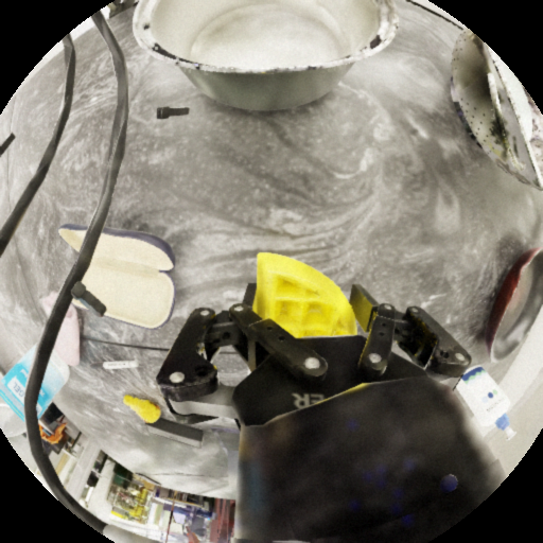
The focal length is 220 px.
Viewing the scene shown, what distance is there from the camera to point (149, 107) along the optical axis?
0.496ft

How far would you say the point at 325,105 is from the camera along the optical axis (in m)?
0.158

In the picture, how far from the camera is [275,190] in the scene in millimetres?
189

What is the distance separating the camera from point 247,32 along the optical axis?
12.0 centimetres

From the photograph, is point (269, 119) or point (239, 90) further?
point (269, 119)

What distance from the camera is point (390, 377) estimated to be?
0.069 metres

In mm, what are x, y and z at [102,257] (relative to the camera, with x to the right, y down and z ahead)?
(-199, -17, 199)

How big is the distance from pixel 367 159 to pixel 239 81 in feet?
0.460

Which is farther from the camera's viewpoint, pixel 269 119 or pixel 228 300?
pixel 228 300

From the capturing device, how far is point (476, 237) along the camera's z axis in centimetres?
20.3

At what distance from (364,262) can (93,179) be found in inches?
12.72

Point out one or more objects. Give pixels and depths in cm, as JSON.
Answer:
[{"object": "frying pan", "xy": [502, 337], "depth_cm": 28.1}, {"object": "black bar", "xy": [178, 430], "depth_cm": 32.2}, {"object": "white pump bottle", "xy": [478, 392], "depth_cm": 24.4}]

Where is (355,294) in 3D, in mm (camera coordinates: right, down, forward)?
(63, 17, 153)

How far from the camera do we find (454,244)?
20.8 cm

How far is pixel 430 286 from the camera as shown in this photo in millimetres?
229

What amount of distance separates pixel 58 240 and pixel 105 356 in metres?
0.205

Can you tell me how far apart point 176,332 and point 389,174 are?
30.5 cm

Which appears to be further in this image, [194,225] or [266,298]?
[194,225]
